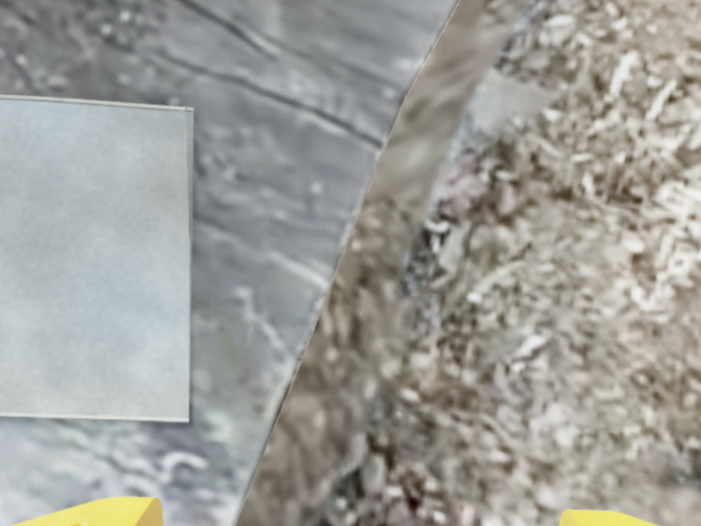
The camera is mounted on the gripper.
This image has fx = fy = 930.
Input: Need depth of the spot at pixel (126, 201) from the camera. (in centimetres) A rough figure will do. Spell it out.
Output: Twenty centimetres
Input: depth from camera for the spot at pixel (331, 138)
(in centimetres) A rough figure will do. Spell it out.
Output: Twenty centimetres
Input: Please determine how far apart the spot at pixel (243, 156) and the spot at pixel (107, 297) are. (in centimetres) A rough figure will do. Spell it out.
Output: Four centimetres
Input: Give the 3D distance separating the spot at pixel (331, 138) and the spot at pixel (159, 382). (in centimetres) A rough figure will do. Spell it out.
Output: Six centimetres
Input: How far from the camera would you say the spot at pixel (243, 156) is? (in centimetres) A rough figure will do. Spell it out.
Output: Twenty centimetres
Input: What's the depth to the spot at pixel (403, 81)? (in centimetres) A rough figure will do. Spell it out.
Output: Twenty centimetres
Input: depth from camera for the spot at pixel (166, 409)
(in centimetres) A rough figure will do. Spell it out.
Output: Twenty centimetres
